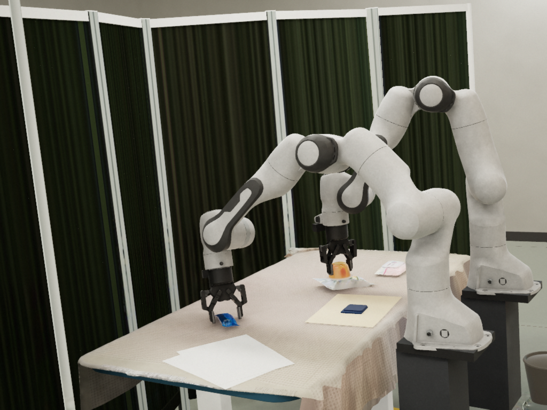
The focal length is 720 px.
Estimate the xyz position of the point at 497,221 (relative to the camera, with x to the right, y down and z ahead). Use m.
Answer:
(0.691, 0.050, 2.223)

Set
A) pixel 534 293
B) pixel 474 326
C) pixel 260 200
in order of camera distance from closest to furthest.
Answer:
pixel 474 326
pixel 260 200
pixel 534 293

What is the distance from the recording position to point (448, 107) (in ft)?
7.182

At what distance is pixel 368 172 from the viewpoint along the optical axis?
1.870 meters

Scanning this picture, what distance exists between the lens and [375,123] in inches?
89.12

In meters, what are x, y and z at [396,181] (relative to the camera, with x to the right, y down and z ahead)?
(0.311, -0.059, 1.819)

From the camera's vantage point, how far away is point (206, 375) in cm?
180.4

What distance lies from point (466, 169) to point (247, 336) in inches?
32.93

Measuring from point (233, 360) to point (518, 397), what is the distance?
1046mm

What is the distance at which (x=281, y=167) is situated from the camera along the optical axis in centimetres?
202.4

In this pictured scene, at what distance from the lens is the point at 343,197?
224.8 cm

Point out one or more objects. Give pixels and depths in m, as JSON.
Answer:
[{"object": "orange fruit jelly cup", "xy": [338, 273], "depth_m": 2.393}, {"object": "cream paper sheet", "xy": [375, 306], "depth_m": 2.242}, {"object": "silver snack bag", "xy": [356, 282], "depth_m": 2.472}, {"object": "white paper sheets", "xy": [220, 365], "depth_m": 1.857}]

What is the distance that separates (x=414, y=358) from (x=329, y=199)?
0.671 m

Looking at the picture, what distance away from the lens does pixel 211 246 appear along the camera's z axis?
208.9 cm

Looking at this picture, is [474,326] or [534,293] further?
[534,293]

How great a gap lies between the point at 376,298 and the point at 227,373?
2.291ft

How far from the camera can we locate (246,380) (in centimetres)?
175.0

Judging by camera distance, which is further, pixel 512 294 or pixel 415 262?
pixel 512 294
